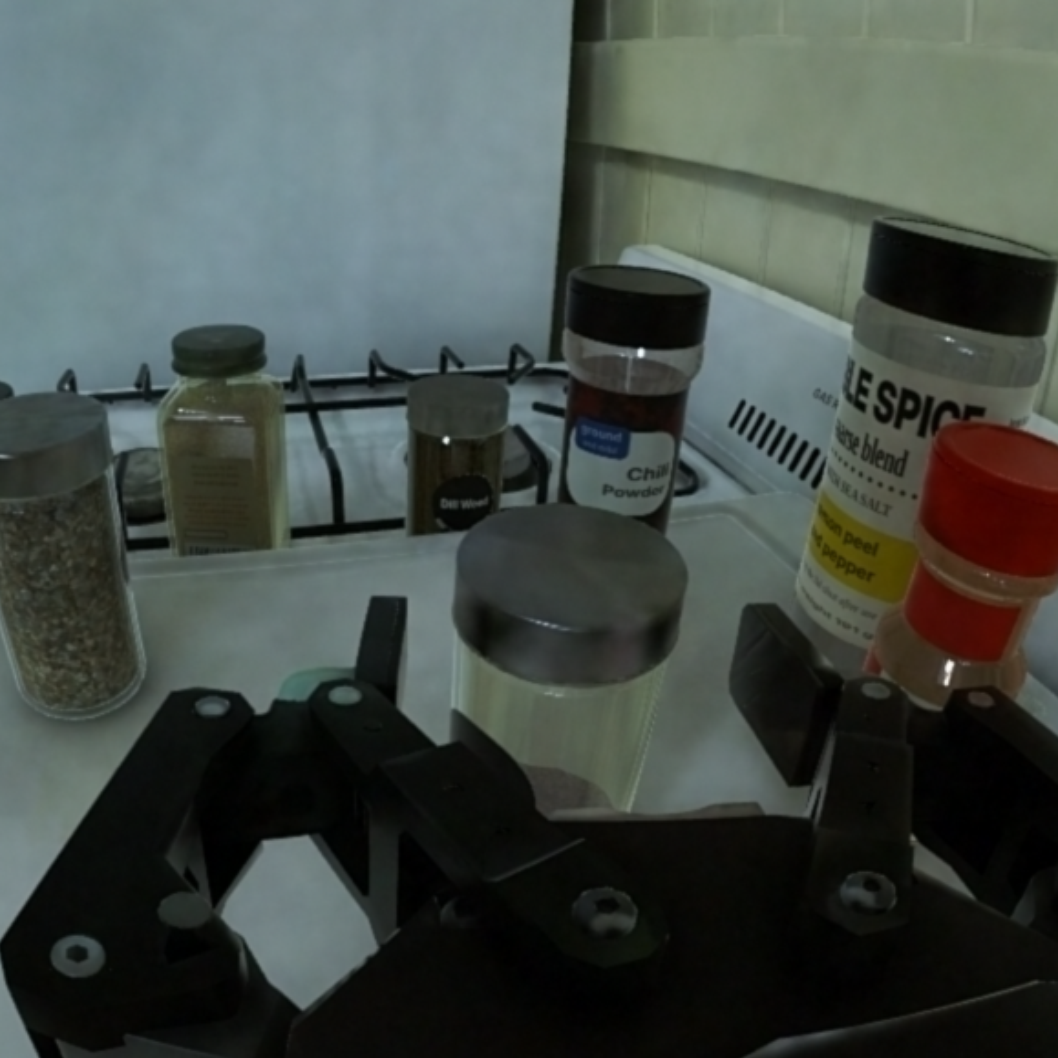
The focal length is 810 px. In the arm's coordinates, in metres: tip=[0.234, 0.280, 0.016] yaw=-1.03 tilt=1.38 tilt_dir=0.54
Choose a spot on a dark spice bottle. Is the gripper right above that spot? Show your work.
Dark spice bottle: pixel (638, 399)
Going straight down, the gripper lands at: (541, 799)
Gap right in the picture ≈ 0.036 m
Gap up in the picture ≈ 0.104 m
Picture right, in the arm's axes = (cos(yaw), sin(yaw)) = (cos(-1.03), sin(-1.03)) = (0.515, -0.857)
Picture up, in the arm's axes = (-sin(yaw), cos(yaw)) = (0.857, 0.515)
Move = gap right * picture right + gap up * picture up = 0.036 * (0.515, -0.857) + 0.104 * (0.857, 0.515) = (0.108, 0.023) m
Target = tip + move = (0.234, 0.280) + (0.108, 0.023) = (0.342, 0.303) m
Length of the move = sqrt(0.108^2 + 0.023^2) = 0.110 m
Lined up (within 0.02 m)? 0.110 >= 0.02, so no
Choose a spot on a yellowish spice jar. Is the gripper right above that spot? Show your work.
Yellowish spice jar: pixel (205, 507)
Going straight down, the gripper lands at: (541, 799)
Gap right in the picture ≈ -0.128 m
Gap up in the picture ≈ 0.168 m
Picture right, in the arm's axes = (cos(yaw), sin(yaw)) = (cos(-1.03), sin(-1.03)) = (0.515, -0.857)
Picture up, in the arm's axes = (-sin(yaw), cos(yaw)) = (0.857, 0.515)
Move = gap right * picture right + gap up * picture up = -0.128 * (0.515, -0.857) + 0.168 * (0.857, 0.515) = (0.078, 0.196) m
Target = tip + move = (0.234, 0.280) + (0.078, 0.196) = (0.312, 0.476) m
Length of the move = sqrt(0.078^2 + 0.196^2) = 0.211 m
Lined up (within 0.02 m)? 0.211 >= 0.02, so no
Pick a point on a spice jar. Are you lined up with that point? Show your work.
Spice jar: pixel (50, 543)
Going straight down, the gripper lands at: (541, 799)
Gap right in the picture ≈ -0.129 m
Gap up in the picture ≈ 0.031 m
Picture right, in the arm's axes = (cos(yaw), sin(yaw)) = (cos(-1.03), sin(-1.03)) = (0.515, -0.857)
Picture up, in the arm's axes = (-sin(yaw), cos(yaw)) = (0.857, 0.515)
Move = gap right * picture right + gap up * picture up = -0.129 * (0.515, -0.857) + 0.031 * (0.857, 0.515) = (-0.040, 0.127) m
Target = tip + move = (0.234, 0.280) + (-0.040, 0.127) = (0.194, 0.407) m
Length of the move = sqrt((-0.040)^2 + 0.127^2) = 0.133 m
Lined up (within 0.02 m)? 0.133 >= 0.02, so no
